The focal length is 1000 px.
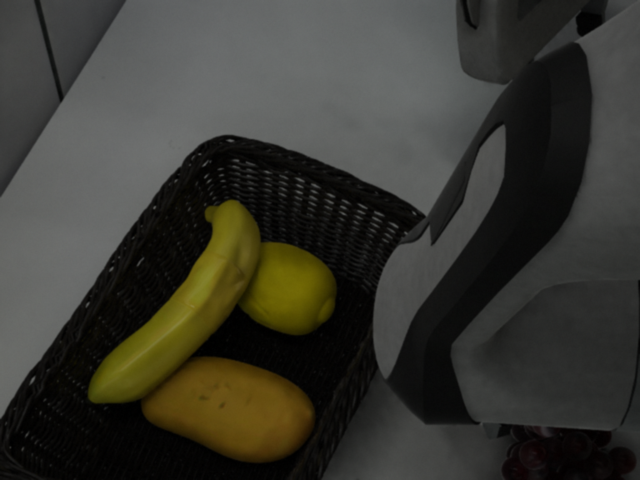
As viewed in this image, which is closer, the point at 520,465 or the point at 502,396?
the point at 502,396

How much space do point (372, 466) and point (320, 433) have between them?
4.28 inches

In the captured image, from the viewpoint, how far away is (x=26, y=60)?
2.649 ft

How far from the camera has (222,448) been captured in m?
0.660

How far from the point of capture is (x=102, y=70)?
0.902 metres

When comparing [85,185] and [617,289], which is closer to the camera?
[617,289]

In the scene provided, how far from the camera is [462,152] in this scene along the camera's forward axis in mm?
866

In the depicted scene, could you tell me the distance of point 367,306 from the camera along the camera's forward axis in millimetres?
764

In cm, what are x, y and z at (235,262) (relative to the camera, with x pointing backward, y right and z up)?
(-68.7, -5.8, -1.6)

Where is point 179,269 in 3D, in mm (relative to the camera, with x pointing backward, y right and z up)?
(-739, -104, -22)

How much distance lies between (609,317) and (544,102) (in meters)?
0.167

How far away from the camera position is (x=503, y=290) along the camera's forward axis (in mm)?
350

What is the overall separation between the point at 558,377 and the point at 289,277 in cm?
30.0

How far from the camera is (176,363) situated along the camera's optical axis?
669 mm

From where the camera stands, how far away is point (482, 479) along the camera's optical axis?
70.3 centimetres

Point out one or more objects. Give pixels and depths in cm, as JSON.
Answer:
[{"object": "yellow banana", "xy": [195, 302], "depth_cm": 66.8}, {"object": "orange-yellow mango", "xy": [232, 417], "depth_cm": 65.4}]

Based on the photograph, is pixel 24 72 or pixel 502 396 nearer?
pixel 502 396

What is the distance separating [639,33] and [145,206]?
1.950 ft
